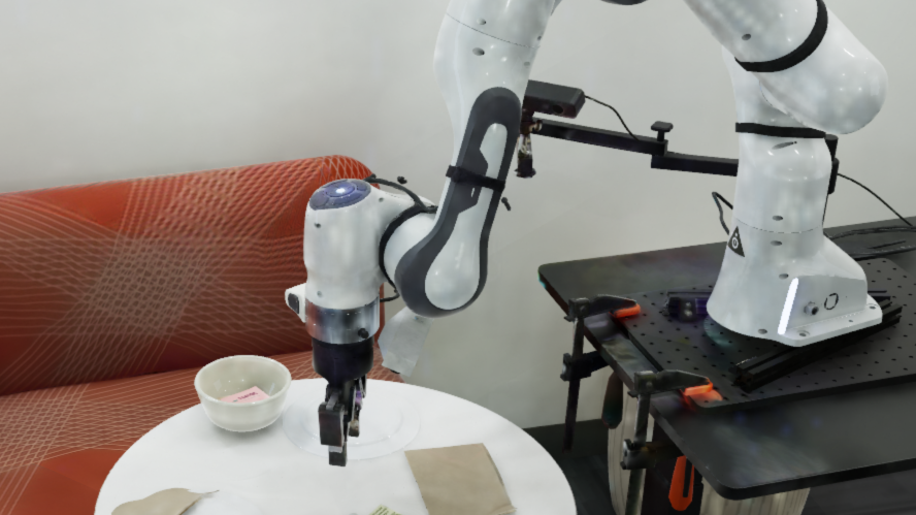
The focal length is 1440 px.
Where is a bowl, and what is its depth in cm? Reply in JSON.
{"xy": [242, 417], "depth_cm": 192.7}
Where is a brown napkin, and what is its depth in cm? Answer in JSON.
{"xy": [465, 492], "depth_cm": 184.0}
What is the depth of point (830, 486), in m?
3.118
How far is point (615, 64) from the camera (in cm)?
276.3
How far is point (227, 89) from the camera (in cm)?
261.5
